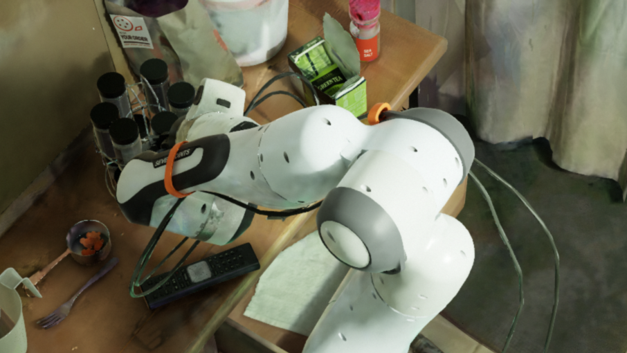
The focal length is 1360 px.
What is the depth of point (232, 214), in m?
1.83
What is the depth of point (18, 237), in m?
2.26
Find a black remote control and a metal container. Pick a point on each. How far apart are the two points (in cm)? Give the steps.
Black remote control: at (225, 269), depth ≈ 218.2 cm
Metal container: at (97, 256), depth ≈ 221.3 cm
Difference in the image plane ≈ 21.1 cm
Depth difference = 221.3 - 218.2 = 3.1 cm
Straight-line distance = √(difference in the image plane² + depth difference²) = √(21.1² + 3.1²) = 21.3 cm
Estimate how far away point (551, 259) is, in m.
3.24
